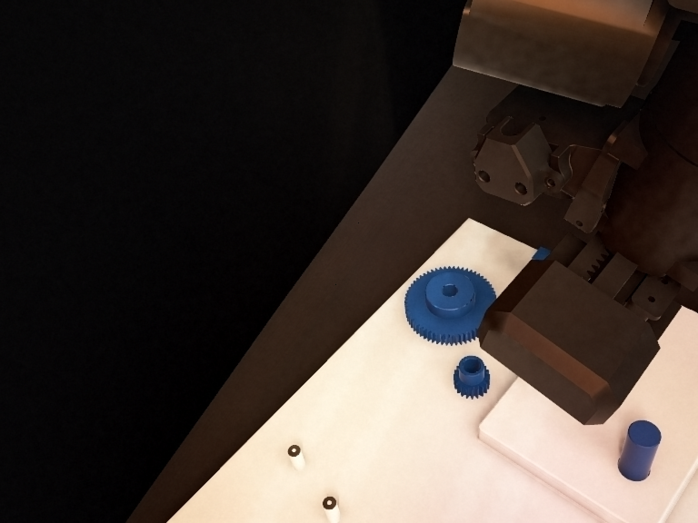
dist the point at 379,372 to the small blue gear at 467,380? (in inches) -> 2.4 in
The small blue cylinder at 640,452 and the point at 413,311: distance? (in inches) -> 6.8 in
How far off is the point at 440,255 from the point at 197,271? (in inches) -> 23.5 in
Tell me the distance between the camera and the small blue cylinder at 640,452. (in inches) -> 14.8 in
